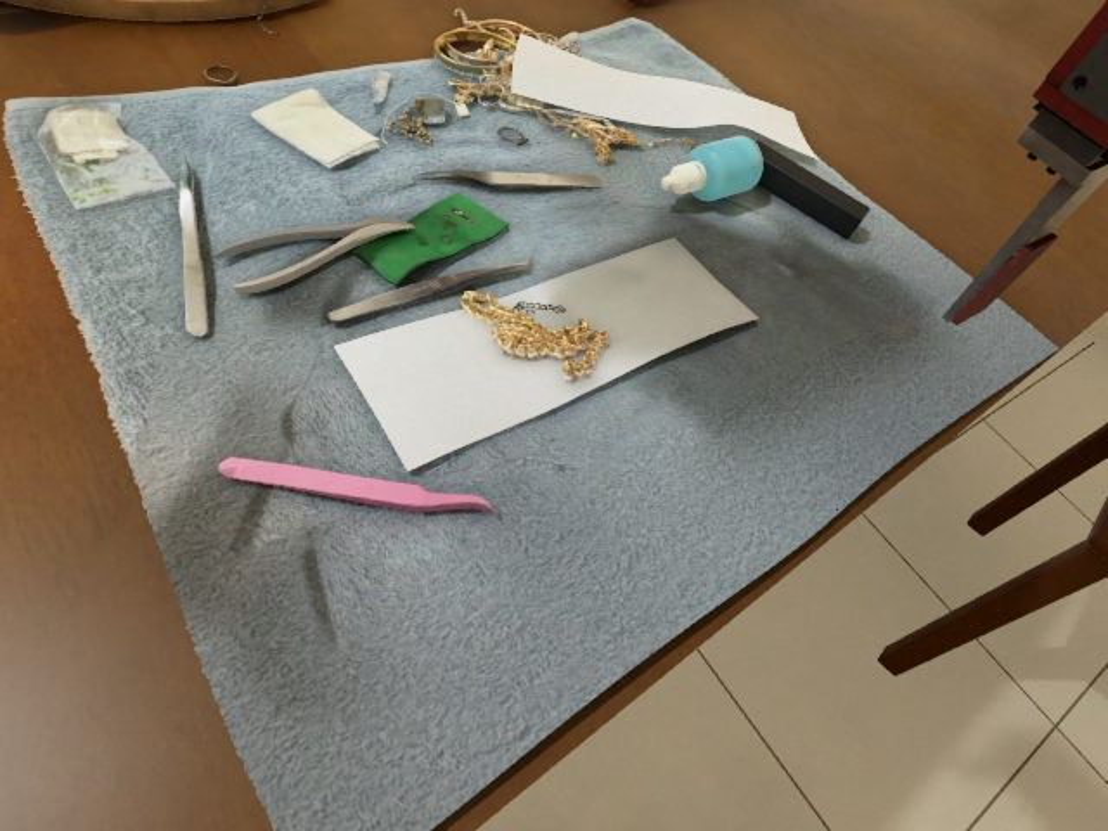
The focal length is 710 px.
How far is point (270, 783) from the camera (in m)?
0.233
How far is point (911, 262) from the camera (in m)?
0.487
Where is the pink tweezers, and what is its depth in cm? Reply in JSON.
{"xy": [348, 482], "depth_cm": 29.2}
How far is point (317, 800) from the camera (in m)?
0.233
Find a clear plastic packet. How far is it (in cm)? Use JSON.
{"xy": [106, 170], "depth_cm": 36.0}
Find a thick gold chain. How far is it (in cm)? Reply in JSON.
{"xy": [560, 345], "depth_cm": 36.2}
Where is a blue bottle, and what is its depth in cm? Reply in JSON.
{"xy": [741, 158], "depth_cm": 45.1}
